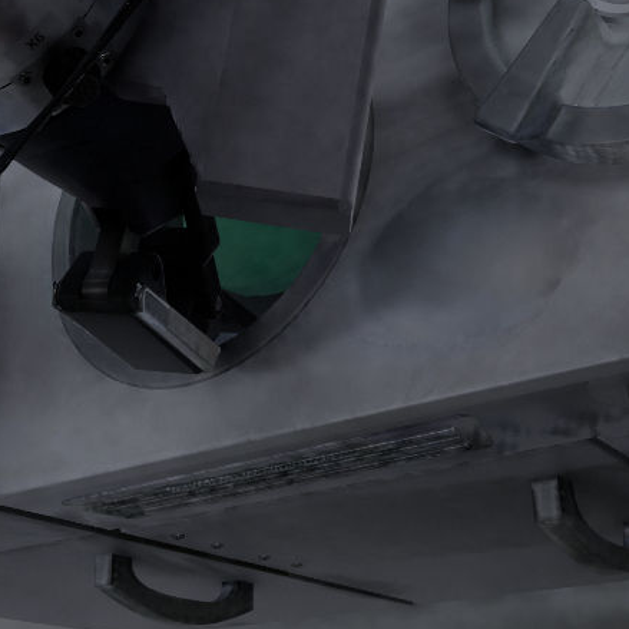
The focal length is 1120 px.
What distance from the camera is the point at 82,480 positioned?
43.9 centimetres

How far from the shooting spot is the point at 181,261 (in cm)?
37.9

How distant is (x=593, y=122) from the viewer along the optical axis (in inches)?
13.41

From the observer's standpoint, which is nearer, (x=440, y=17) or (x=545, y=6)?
(x=545, y=6)

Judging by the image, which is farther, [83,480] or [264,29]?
[83,480]

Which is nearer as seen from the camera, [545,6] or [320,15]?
[320,15]

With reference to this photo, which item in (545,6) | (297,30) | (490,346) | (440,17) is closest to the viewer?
(297,30)

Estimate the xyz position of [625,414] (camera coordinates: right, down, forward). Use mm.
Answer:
(105, 34, 391)

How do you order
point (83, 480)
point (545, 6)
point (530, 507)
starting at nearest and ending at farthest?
point (545, 6)
point (83, 480)
point (530, 507)

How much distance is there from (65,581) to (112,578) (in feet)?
0.303

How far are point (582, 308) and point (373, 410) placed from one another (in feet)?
0.246

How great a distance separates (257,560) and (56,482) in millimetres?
194

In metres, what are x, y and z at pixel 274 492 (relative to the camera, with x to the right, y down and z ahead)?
(-0.017, 0.075, 0.477)

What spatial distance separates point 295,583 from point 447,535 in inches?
5.89

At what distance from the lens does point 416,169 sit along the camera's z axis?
0.389m

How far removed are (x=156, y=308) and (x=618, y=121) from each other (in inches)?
5.85

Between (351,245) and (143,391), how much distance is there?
102 millimetres

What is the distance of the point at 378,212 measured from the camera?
1.288ft

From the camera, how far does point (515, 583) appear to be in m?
0.699

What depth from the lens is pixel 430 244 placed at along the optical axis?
0.376m

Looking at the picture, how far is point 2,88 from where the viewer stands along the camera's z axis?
261mm

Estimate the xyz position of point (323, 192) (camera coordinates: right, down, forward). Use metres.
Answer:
(0.002, -0.027, 0.252)

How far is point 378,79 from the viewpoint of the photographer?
1.352 feet
